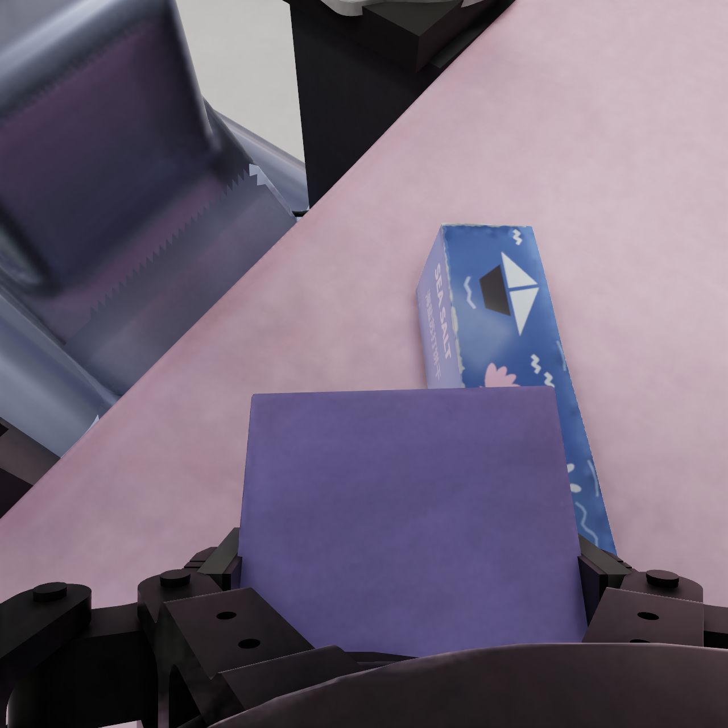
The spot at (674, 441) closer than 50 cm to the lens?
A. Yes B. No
A
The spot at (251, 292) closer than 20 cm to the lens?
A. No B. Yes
A
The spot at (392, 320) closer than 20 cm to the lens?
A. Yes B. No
B
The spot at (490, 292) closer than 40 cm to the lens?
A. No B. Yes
B
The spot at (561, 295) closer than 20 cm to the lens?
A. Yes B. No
B
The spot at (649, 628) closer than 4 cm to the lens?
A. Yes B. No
B
